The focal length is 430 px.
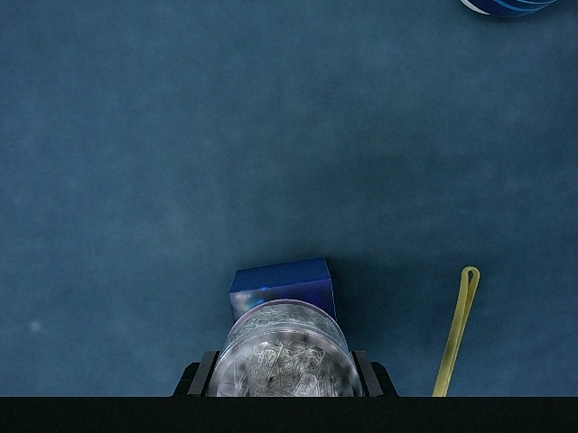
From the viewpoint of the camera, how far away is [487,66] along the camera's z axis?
9.05 inches

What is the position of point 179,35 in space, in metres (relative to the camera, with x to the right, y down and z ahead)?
(-0.058, -0.095, 0.225)

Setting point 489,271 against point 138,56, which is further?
point 489,271

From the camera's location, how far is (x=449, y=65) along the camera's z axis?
9.04 inches

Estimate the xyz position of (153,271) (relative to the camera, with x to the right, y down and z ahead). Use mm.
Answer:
(-78, 32, 246)

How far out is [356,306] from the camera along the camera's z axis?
0.251 m

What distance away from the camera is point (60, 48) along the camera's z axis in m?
0.225

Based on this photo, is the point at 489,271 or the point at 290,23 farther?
the point at 489,271

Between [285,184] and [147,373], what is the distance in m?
0.141

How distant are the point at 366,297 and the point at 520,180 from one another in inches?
4.29

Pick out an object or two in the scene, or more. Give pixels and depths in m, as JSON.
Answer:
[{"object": "yellow tape measure", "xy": [449, 352], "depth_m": 0.221}]

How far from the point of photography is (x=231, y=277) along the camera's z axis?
247mm

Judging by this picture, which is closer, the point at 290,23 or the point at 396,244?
the point at 290,23

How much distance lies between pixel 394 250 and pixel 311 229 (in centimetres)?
4.9

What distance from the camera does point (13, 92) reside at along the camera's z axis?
0.748 feet

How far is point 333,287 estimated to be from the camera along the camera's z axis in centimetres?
24.9

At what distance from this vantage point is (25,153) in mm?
234

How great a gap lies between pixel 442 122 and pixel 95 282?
21.5cm
